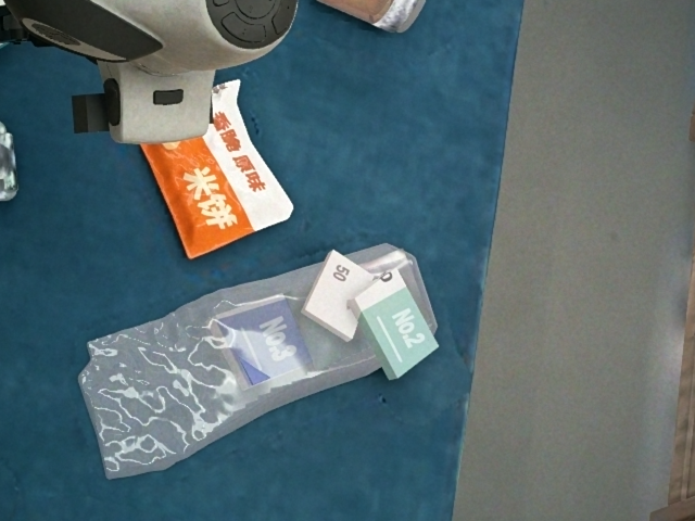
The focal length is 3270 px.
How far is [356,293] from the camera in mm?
2552

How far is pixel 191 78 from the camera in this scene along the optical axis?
2131 millimetres

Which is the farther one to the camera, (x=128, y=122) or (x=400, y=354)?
(x=400, y=354)

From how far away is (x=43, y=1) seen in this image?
6.513 ft

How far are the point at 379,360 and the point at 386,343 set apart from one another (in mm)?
16

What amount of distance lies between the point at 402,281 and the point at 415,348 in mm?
54

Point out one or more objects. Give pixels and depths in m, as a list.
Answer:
- clear plastic bag (146,388): 2.485 m

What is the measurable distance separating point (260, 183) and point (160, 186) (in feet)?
0.261

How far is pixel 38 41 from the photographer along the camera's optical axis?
222.6 centimetres

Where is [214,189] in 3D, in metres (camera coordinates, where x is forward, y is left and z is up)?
(2.539, 0.103, 0.055)

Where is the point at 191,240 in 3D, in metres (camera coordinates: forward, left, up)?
(2.533, 0.121, 0.016)

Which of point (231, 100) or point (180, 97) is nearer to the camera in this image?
point (180, 97)

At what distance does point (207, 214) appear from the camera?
8.312 ft

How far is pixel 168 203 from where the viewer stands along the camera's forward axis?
8.332 feet

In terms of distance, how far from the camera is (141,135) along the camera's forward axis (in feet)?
6.980

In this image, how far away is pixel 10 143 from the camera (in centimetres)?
248.4

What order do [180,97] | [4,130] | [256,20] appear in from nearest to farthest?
1. [256,20]
2. [180,97]
3. [4,130]

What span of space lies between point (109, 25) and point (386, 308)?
612 millimetres
